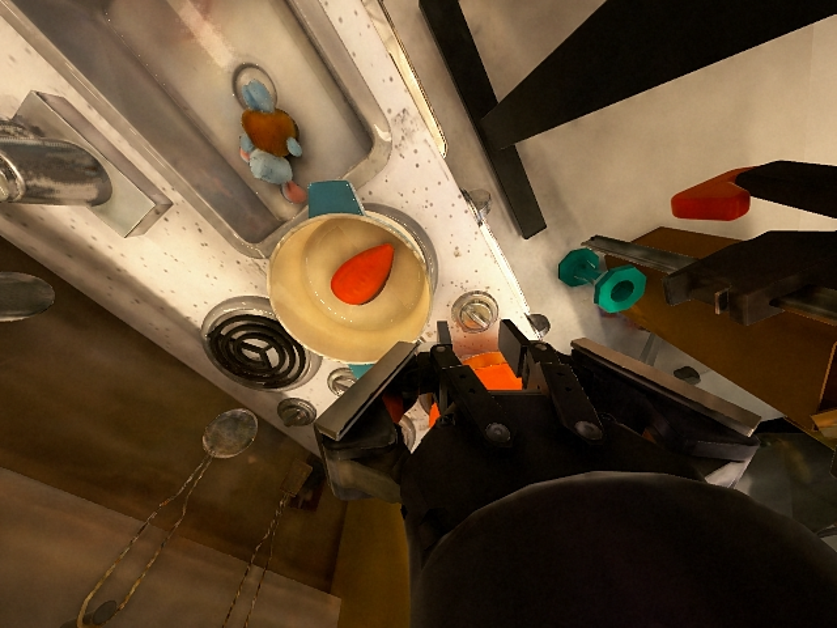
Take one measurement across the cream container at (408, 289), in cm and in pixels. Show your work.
True size ~ 12.6 cm
Edge pixels: (297, 340), (397, 222)
Size in the image = sqrt((397 - 297)**2 + (340 - 222)**2) = 155 px
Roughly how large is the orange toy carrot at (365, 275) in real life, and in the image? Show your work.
True size ~ 6.3 cm
Edge pixels: (337, 297), (393, 255)
Size in the image = sqrt((393 - 337)**2 + (297 - 255)**2) = 70 px
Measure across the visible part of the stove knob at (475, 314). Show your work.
True size ~ 3.5 cm
Edge pixels: (459, 314), (491, 314)
Size in the image = 491 - 459 = 32 px
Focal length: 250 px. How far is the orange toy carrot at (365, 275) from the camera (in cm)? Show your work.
Depth = focal length * true size / size in the image = 250 * 6.3 / 70 = 22.5 cm
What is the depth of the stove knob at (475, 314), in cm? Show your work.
Depth = focal length * true size / size in the image = 250 * 3.5 / 32 = 27.3 cm
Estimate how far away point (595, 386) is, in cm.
11.0
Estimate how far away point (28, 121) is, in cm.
18.0
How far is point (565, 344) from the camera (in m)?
1.01
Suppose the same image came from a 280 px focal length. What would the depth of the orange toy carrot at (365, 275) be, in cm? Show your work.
Depth = focal length * true size / size in the image = 280 * 6.3 / 70 = 25.2 cm
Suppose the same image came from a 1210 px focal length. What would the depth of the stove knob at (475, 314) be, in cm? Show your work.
Depth = focal length * true size / size in the image = 1210 * 3.5 / 32 = 132.3 cm
